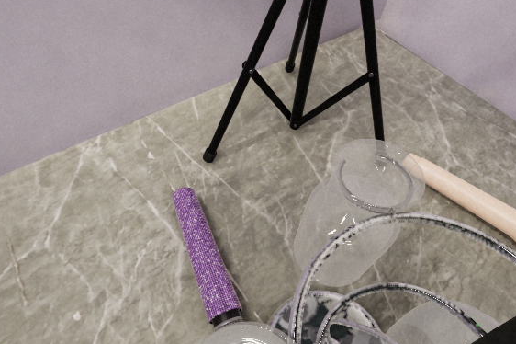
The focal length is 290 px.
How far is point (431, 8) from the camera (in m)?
0.63
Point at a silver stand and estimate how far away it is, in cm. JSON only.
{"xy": [334, 334], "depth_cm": 32.9}
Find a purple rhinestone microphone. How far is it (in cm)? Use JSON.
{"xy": [217, 299], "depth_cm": 32.4}
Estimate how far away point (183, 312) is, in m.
0.36
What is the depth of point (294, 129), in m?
0.51
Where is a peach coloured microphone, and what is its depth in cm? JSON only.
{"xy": [502, 219], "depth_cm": 40.2}
